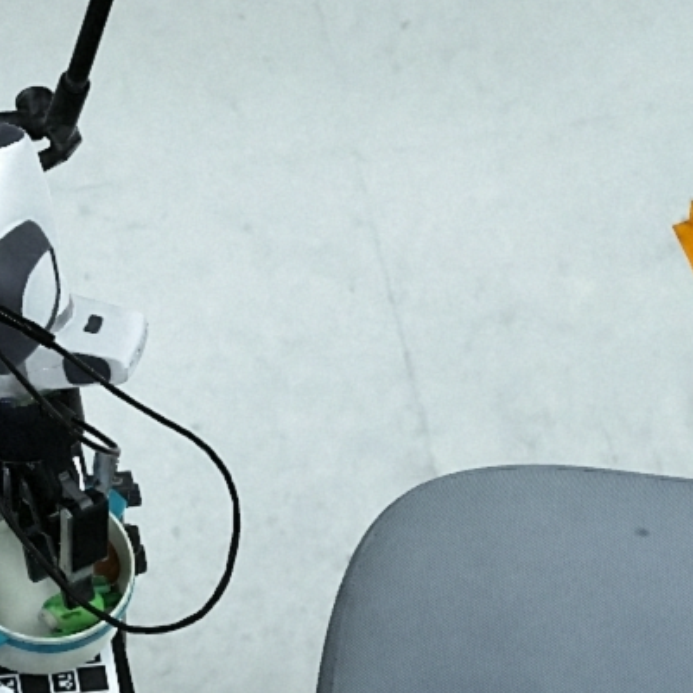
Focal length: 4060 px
Question: Depth reading at the spot at pixel 372,451? Report lengths in metres.
Answer: 3.91 meters.

Question: how far between the spot at pixel 363,626 and the spot at pixel 317,133
Report lengths in metres.
Answer: 1.03 meters.

Question: Hey, which is nearer the camera, the spot at pixel 363,626 or the spot at pixel 348,71?
Answer: The spot at pixel 363,626.

